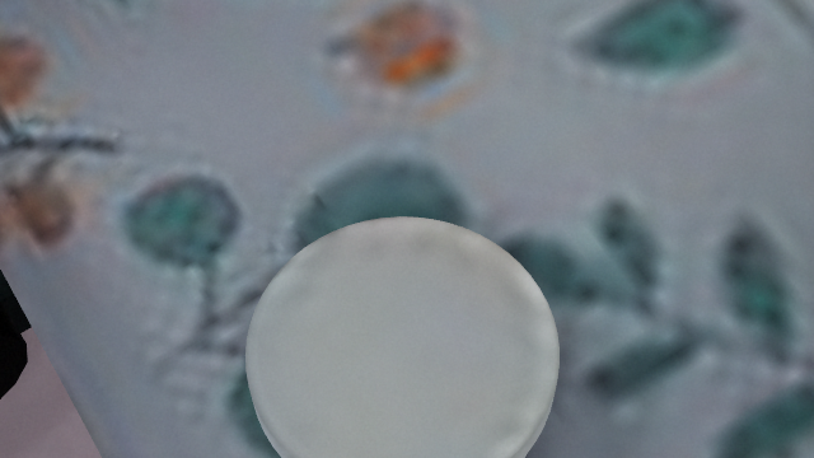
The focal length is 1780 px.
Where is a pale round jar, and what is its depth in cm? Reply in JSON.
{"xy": [444, 298], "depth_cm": 32.4}
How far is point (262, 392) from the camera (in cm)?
31.7
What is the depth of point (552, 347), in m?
0.319
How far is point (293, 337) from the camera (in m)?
0.321
